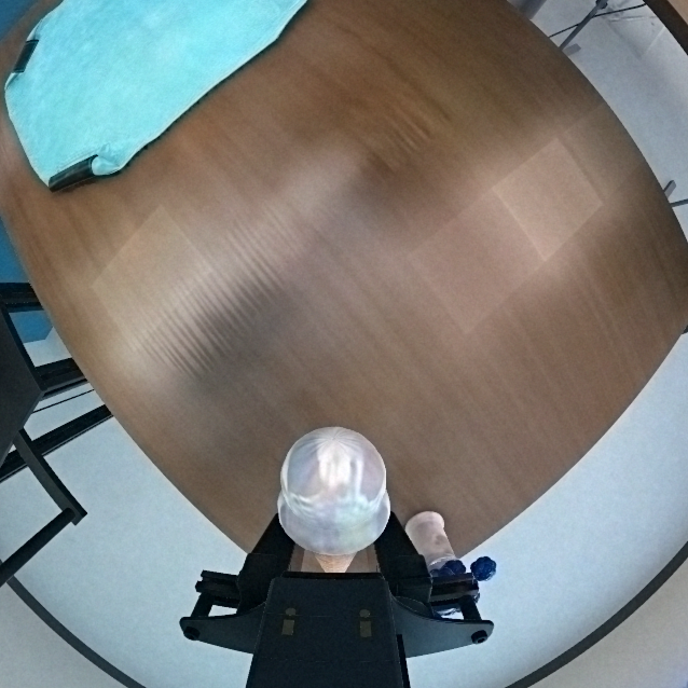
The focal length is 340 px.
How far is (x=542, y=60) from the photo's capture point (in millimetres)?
177

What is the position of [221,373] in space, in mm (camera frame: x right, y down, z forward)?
(-77, 19, 207)

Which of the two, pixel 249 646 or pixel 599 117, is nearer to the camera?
pixel 249 646

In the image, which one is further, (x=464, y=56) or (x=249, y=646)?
(x=464, y=56)

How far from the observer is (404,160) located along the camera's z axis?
0.626ft

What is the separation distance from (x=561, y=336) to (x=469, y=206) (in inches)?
4.32

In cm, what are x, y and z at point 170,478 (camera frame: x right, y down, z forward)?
(-12.7, 9.8, 21.7)

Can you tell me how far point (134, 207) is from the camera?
0.628ft

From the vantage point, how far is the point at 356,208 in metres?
0.195

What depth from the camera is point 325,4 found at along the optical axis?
0.561 ft

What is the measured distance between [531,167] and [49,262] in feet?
1.196

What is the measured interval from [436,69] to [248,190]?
15.8 cm

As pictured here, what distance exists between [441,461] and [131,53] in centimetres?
39.8

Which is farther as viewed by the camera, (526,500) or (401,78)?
(526,500)

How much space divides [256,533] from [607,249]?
339 millimetres

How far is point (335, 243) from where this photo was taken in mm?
197

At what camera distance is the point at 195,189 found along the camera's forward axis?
19.1 cm

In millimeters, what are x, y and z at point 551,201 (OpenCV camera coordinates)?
(144, -99, 194)

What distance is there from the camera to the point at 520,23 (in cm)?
17.2

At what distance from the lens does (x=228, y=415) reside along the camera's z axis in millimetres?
210

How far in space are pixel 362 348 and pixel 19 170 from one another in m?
0.343
